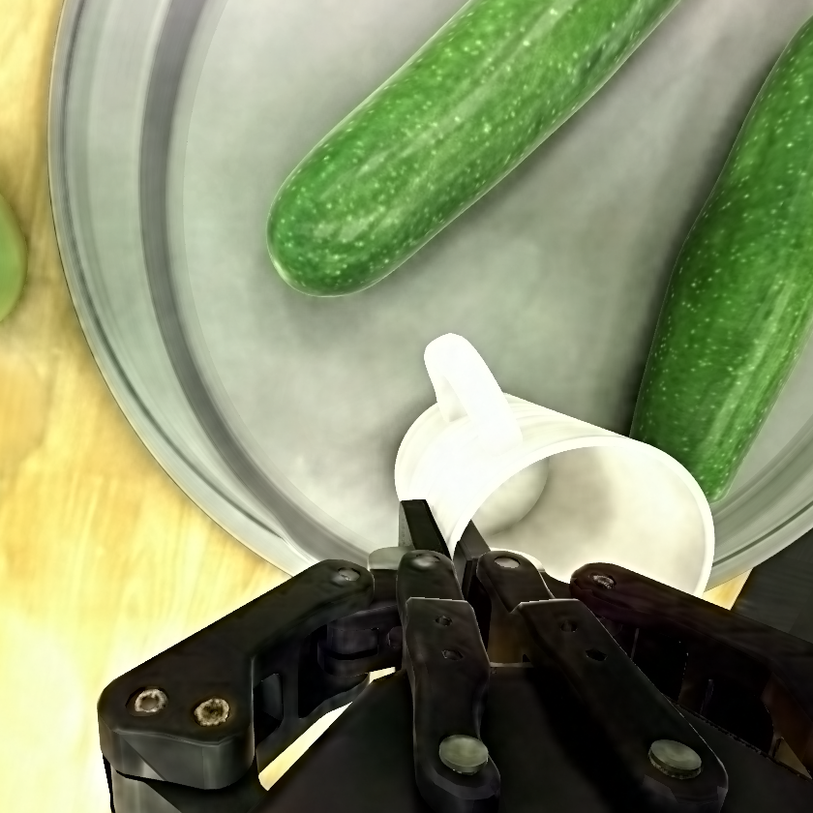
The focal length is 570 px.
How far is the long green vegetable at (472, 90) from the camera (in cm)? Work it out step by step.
Actual span ≈ 4.3 cm
Edges: (426, 42), (531, 152)
Apparent span = sqrt((531 - 426)^2 + (152 - 42)^2) = 152 px
Depth = focal length * actual span / apparent span = 570 * 4.3 / 152 = 16.1 cm
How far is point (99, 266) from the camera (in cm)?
19.0
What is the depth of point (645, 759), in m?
0.070
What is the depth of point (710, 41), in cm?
20.0
